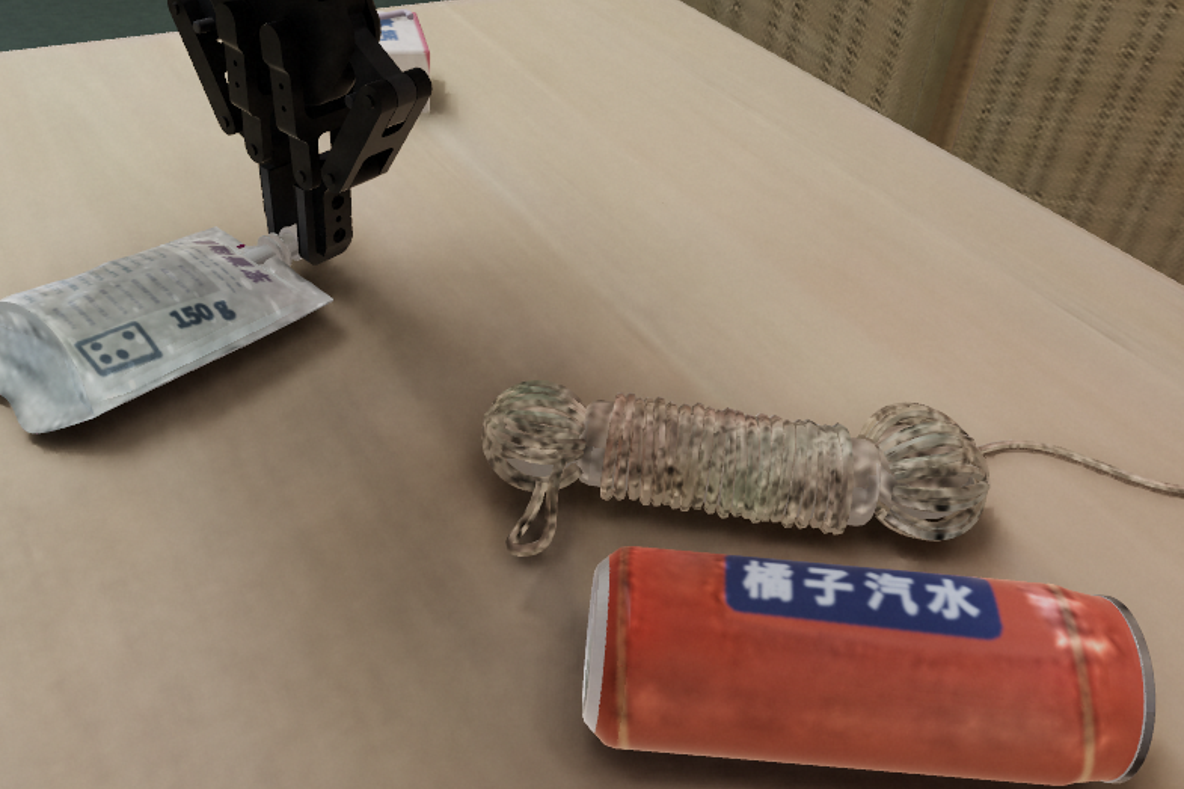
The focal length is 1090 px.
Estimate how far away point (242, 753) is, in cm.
28.9
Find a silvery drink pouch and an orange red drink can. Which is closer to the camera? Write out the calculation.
Silvery drink pouch: pixel (189, 281), depth ~ 41.1 cm
Orange red drink can: pixel (895, 691), depth ~ 27.4 cm
Depths: 27.4 < 41.1
Closer: orange red drink can
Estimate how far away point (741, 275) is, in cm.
50.8
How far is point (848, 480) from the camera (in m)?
0.353
